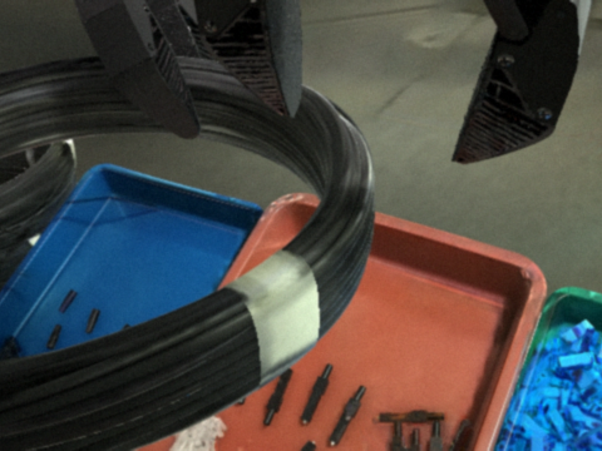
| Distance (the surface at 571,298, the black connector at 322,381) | 0.224 meters |
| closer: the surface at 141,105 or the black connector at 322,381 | the surface at 141,105 |
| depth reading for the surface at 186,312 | 0.243 meters |
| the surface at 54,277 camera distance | 0.802 meters |
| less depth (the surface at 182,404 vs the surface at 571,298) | the surface at 182,404 |
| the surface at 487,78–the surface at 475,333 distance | 0.472 meters |
